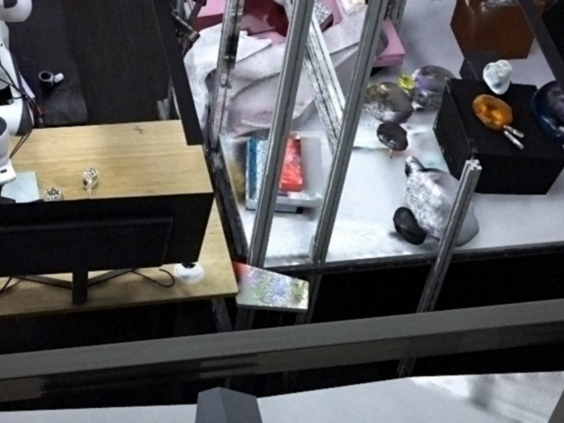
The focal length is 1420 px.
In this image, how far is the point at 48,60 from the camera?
16.568ft

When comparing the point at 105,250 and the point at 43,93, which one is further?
the point at 43,93

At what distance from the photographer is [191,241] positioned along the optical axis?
13.913 feet

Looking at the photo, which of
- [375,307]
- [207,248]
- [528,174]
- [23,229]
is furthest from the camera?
[375,307]

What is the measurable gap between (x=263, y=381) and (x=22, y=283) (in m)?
0.93

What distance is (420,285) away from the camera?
5.51 m

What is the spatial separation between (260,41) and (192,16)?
0.37 m

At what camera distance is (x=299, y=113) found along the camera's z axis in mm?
4917

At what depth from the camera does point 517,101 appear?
486.5cm

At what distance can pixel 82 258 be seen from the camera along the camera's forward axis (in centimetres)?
414.7

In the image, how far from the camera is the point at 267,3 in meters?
5.12

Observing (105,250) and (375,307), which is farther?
(375,307)

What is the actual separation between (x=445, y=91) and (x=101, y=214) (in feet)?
4.73

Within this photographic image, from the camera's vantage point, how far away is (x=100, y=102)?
5.95 meters

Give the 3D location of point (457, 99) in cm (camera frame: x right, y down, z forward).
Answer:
(59.2, -37.8, 479.1)

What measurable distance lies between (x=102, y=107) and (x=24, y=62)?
93.8 centimetres

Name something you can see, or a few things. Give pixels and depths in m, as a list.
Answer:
- computer monitor (185,219): 4.117 m
- book (250,143): 4.839 m

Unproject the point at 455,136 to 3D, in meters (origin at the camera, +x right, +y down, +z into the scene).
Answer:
(0.587, -0.255, 4.826)
